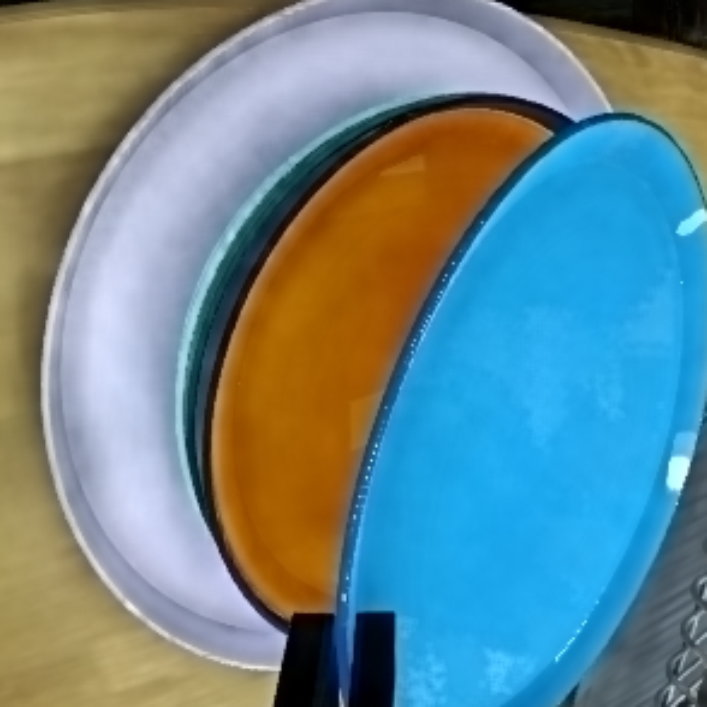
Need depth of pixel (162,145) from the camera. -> About 17.1 centimetres.
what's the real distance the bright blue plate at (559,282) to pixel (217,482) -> About 9.4 centimetres.
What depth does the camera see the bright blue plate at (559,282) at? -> About 14.4 centimetres.
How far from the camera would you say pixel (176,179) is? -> About 17.6 centimetres.
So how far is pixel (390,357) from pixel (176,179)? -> About 7.9 centimetres.
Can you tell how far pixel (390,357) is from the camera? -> About 19.9 centimetres.
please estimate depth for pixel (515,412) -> About 14.4 centimetres.
